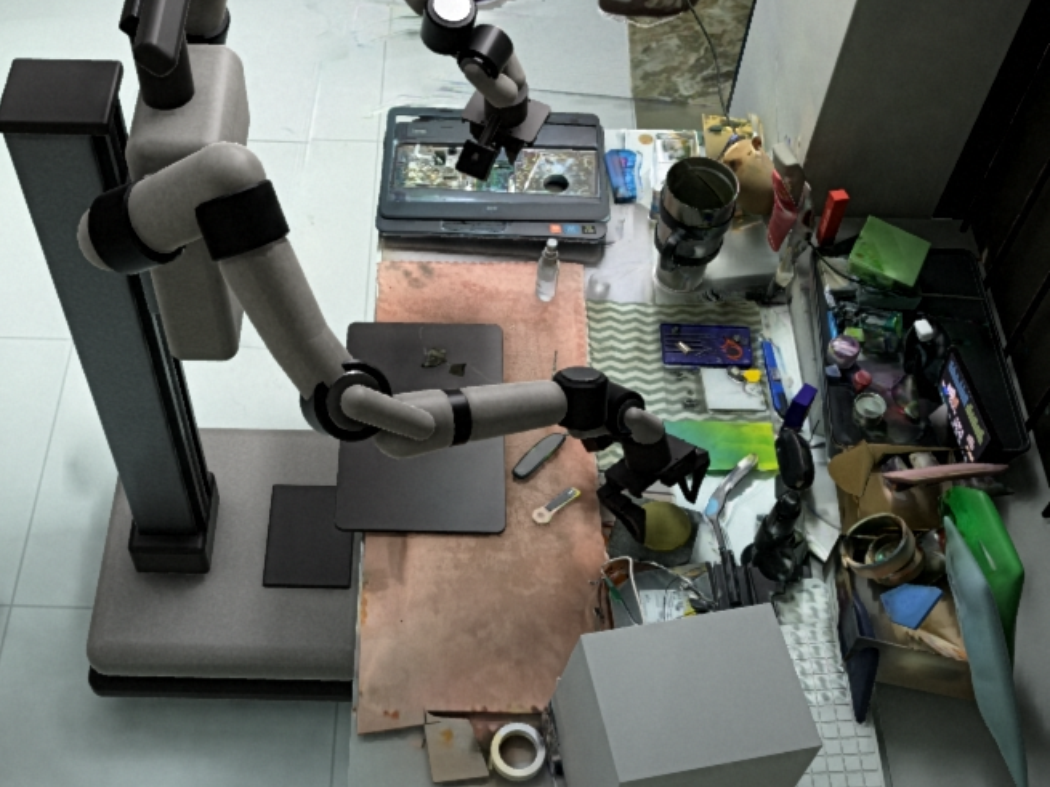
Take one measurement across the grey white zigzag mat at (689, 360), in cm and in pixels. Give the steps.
Actual size: about 24.6 cm
Endpoints: (588, 359), (764, 362)
Size in pixels = sqrt((764 - 588)^2 + (362 - 359)^2) = 176 px
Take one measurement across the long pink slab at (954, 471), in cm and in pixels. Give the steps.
Actual size: about 13.3 cm
Endpoints: (891, 479), (1008, 465)
Size in pixels = sqrt((1008 - 891)^2 + (479 - 465)^2) = 118 px
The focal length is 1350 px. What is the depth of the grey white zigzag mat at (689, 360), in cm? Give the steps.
Depth = focal length * actual size / size in pixels = 1350 * 24.6 / 176 = 188.7 cm
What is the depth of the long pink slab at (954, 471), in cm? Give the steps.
Depth = focal length * actual size / size in pixels = 1350 * 13.3 / 118 = 152.2 cm
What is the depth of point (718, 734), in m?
1.277
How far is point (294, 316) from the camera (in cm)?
140.3
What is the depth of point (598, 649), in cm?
132.7
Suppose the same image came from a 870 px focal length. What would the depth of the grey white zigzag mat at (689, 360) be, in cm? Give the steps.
Depth = focal length * actual size / size in pixels = 870 * 24.6 / 176 = 121.6 cm
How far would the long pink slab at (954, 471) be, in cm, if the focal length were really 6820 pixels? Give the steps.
Depth = focal length * actual size / size in pixels = 6820 * 13.3 / 118 = 768.7 cm
